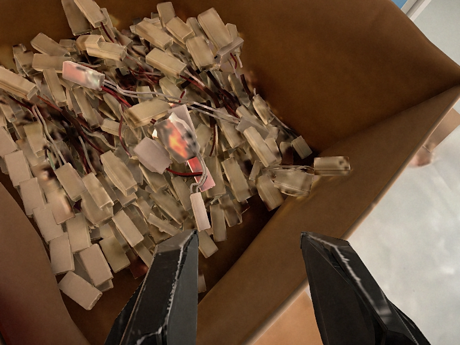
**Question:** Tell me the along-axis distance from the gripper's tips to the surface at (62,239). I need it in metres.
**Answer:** 0.086m

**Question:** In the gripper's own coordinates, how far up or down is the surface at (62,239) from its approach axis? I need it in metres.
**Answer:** Down by 0.052m

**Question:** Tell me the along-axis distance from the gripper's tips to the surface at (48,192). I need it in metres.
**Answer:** 0.107m

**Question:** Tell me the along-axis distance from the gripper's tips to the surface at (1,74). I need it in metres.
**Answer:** 0.139m

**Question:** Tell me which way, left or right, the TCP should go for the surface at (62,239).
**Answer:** Left

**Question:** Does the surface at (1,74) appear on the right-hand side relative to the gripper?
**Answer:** No

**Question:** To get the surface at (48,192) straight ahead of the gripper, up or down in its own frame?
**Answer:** Down

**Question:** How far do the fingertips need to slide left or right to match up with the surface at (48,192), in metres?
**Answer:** Left by 0.127m

